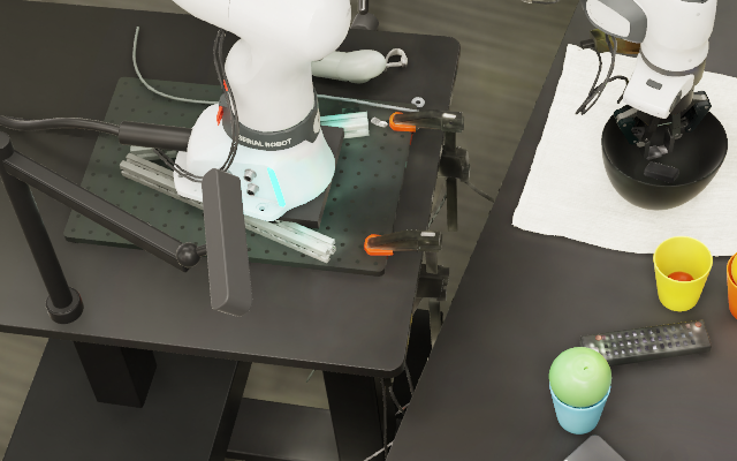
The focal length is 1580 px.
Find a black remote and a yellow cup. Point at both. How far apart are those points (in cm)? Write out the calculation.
Black remote: pixel (625, 345), depth ≈ 210.5 cm
Yellow cup: pixel (683, 259), depth ≈ 216.0 cm
Offset across the image ≈ 14.3 cm
Depth offset = 216.0 - 210.5 = 5.5 cm
Distance = sqrt(offset across the image^2 + depth offset^2) = sqrt(14.3^2 + 5.5^2) = 15.3 cm
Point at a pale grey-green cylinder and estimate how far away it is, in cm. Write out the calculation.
Location: (365, 61)
Edges: (358, 50), (359, 82)
Size in the image = sqrt((359 - 358)^2 + (82 - 50)^2) = 32 px
Actual size ≈ 4.7 cm
Depth = focal length * actual size / size in the image = 1580 * 4.7 / 32 = 232.1 cm
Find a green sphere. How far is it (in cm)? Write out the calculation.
Location: (577, 388)
Edges: (549, 376), (611, 376)
Size in the image = 611 - 549 = 62 px
Actual size ≈ 7.7 cm
Depth = focal length * actual size / size in the image = 1580 * 7.7 / 62 = 196.2 cm
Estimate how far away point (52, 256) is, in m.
2.020
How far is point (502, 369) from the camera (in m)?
2.123
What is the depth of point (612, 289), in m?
2.188
